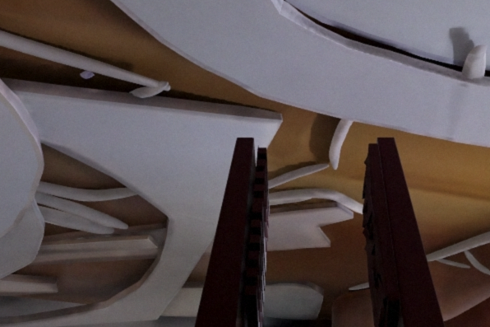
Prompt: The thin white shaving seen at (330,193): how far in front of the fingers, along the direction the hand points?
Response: Around 9.2 centimetres.

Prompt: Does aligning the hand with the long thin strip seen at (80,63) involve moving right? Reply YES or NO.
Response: NO.

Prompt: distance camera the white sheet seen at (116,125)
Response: Around 22.4 centimetres.

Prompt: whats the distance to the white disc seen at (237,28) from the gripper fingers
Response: Around 5.1 centimetres.

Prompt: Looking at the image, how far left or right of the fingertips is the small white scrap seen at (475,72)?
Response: Right: 5.0 centimetres.

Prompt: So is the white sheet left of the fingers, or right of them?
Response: Left.

